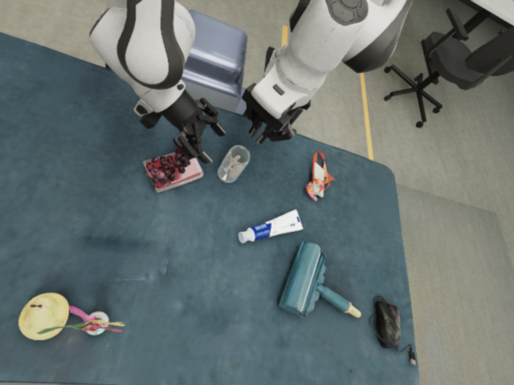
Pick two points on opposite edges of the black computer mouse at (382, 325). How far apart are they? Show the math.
True span ≈ 7.7 cm
Opposite edges: (373, 329), (399, 320)
Span in pixels = √((399 - 373)² + (329 - 320)²) = 28 px
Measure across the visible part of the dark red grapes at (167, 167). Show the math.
True span ≈ 6.0 cm
Opposite edges: (160, 157), (175, 177)
Span in pixels = √((175 - 160)² + (177 - 157)²) = 25 px
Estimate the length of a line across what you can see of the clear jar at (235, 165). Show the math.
True span ≈ 5.5 cm
Opposite edges: (224, 158), (243, 170)
Span in pixels = √((243 - 224)² + (170 - 158)²) = 22 px
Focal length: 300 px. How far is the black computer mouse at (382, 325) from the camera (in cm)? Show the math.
Distance = focal length · true span / span in pixels = 300 · 7.7 / 28 = 82.5 cm
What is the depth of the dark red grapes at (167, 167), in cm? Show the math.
Distance = focal length · true span / span in pixels = 300 · 6.0 / 25 = 72.0 cm
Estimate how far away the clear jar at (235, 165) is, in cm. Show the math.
Distance = focal length · true span / span in pixels = 300 · 5.5 / 22 = 75.0 cm
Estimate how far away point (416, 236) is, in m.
2.049
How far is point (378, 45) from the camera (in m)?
0.478
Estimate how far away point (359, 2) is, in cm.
39.9
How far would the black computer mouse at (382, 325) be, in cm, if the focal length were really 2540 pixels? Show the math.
Distance = focal length · true span / span in pixels = 2540 · 7.7 / 28 = 698.5 cm
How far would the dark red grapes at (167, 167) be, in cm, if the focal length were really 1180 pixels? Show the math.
Distance = focal length · true span / span in pixels = 1180 · 6.0 / 25 = 283.2 cm
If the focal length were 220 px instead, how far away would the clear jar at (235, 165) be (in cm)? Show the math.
Distance = focal length · true span / span in pixels = 220 · 5.5 / 22 = 55.0 cm
